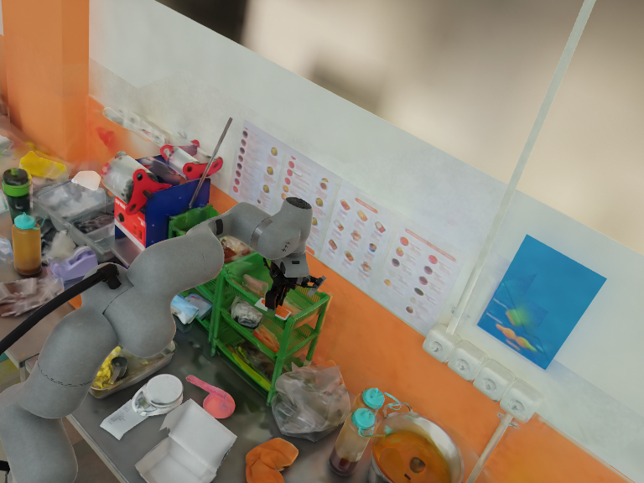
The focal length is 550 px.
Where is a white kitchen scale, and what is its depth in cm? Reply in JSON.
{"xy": [156, 394], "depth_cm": 162.9}
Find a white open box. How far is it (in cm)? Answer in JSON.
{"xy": [177, 458], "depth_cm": 150.8}
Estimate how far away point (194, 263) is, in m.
1.084
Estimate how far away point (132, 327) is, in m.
1.006
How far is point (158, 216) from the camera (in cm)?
181.6
